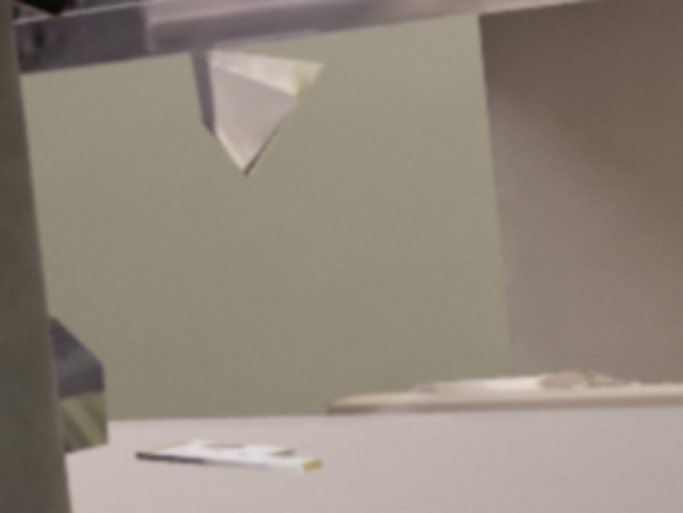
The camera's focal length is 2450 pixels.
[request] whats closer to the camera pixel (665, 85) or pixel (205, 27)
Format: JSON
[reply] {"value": "pixel (205, 27)"}
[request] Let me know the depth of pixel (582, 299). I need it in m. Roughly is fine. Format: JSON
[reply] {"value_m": 1.9}
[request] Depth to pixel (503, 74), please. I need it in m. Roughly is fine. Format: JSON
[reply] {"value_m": 1.9}
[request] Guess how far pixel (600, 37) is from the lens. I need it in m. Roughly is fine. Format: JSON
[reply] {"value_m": 1.9}
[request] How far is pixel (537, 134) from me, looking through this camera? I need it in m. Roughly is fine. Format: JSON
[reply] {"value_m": 1.9}
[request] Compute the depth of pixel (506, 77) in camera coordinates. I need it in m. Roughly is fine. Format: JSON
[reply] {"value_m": 1.9}
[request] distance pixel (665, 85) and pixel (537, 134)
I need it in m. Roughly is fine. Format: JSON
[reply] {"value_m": 0.1}
